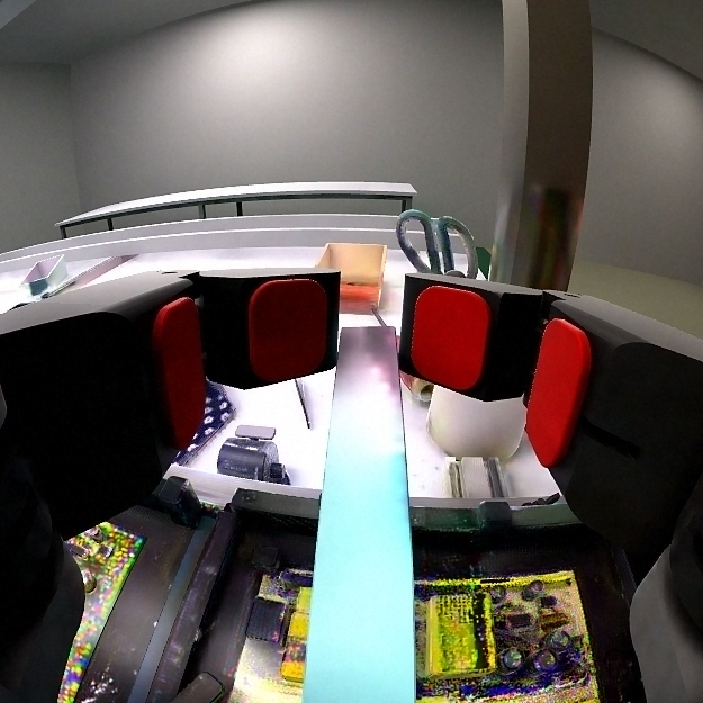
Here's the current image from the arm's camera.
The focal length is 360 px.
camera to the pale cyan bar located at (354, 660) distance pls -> approx. 57 mm
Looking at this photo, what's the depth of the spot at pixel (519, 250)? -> approx. 314 mm
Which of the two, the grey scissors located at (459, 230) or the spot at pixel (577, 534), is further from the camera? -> the grey scissors located at (459, 230)
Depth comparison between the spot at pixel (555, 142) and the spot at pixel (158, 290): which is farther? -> the spot at pixel (555, 142)
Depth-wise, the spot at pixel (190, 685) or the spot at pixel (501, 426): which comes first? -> the spot at pixel (190, 685)
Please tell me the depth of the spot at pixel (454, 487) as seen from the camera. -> approx. 234 mm
